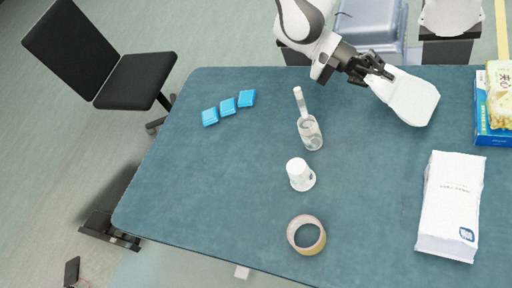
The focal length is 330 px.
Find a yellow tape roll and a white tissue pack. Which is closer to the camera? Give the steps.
Yellow tape roll: at (303, 217), depth ≈ 83.6 cm
White tissue pack: at (441, 211), depth ≈ 67.9 cm
Comparison: 67.9 < 83.6
Closer to the camera: white tissue pack
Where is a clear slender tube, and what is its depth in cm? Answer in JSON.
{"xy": [301, 107], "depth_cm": 88.2}
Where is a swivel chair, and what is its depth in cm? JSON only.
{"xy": [65, 30], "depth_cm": 181.4}
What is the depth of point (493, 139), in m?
0.800
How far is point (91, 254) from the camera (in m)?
1.990
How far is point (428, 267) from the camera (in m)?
0.729
